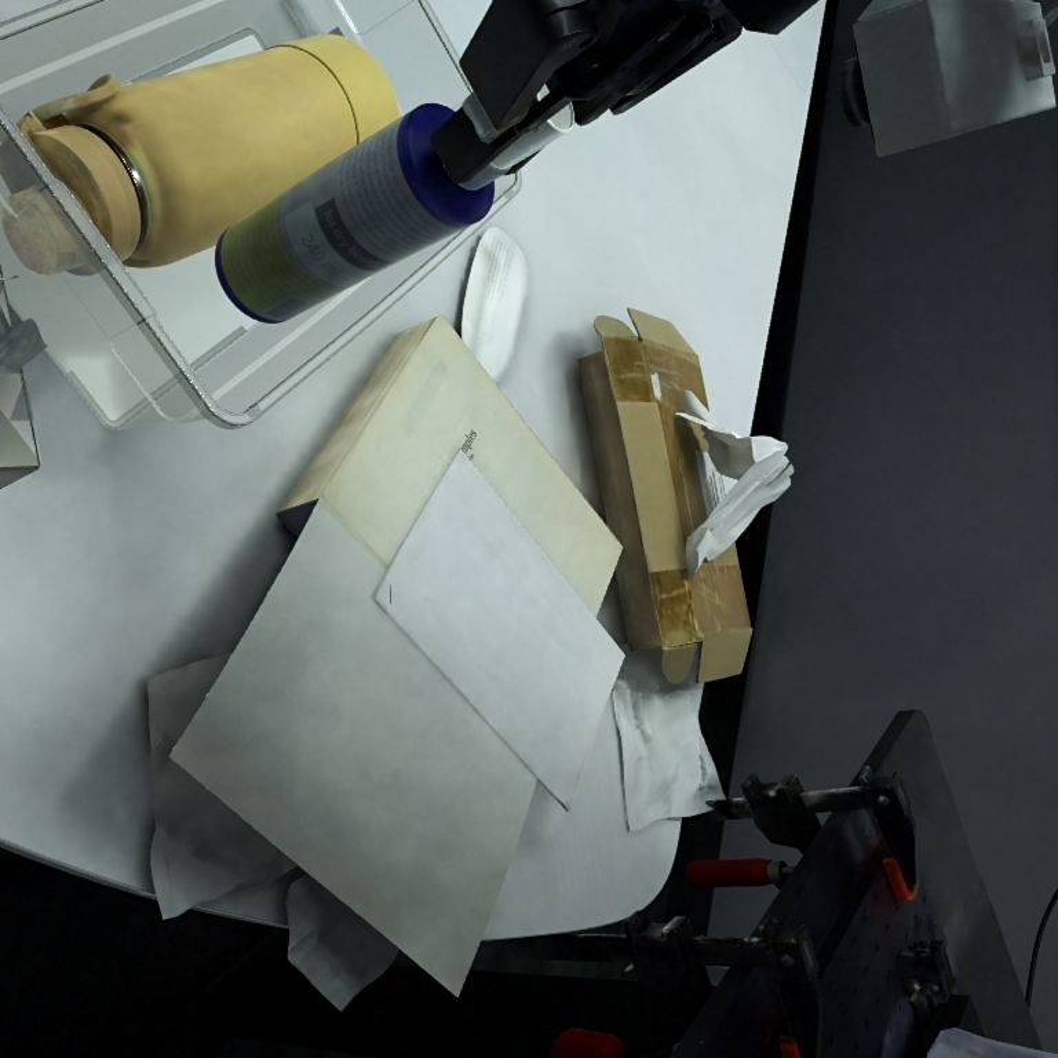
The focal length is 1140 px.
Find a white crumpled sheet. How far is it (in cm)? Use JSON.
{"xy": [766, 473], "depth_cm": 89.8}
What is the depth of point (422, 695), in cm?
68.8
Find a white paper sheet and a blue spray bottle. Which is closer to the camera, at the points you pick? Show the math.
White paper sheet: at (503, 604), depth ≈ 76.8 cm
Blue spray bottle: at (411, 211), depth ≈ 46.0 cm
Comparison: 46.0 < 76.8
Closer: blue spray bottle
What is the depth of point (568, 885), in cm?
82.7
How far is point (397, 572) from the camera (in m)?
0.696
